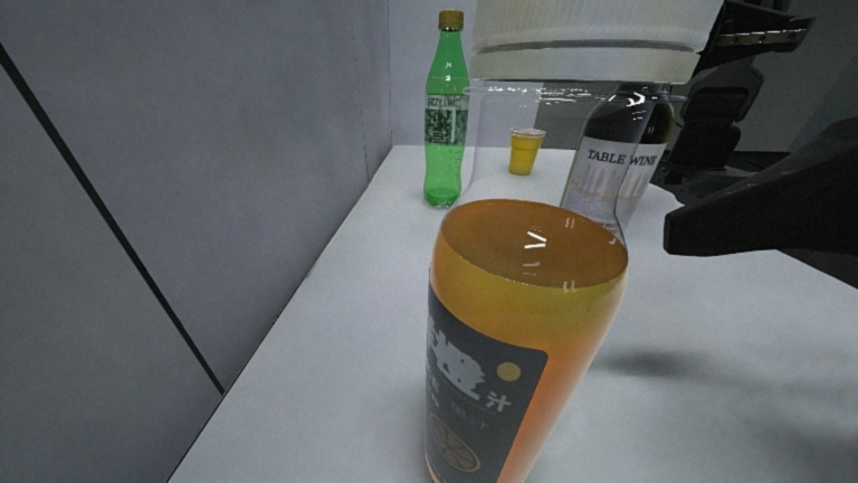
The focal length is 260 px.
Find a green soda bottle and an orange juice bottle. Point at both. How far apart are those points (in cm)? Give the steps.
Green soda bottle: pixel (449, 114), depth ≈ 34.3 cm
Orange juice bottle: pixel (521, 237), depth ≈ 5.3 cm
Offset across the image ≈ 16.7 cm
Depth offset = 34.3 - 5.3 = 29.0 cm
Distance = √(offset across the image² + depth offset²) = √(16.7² + 29.0²) = 33.5 cm
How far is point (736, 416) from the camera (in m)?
0.16
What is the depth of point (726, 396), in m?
0.17
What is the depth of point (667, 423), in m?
0.16
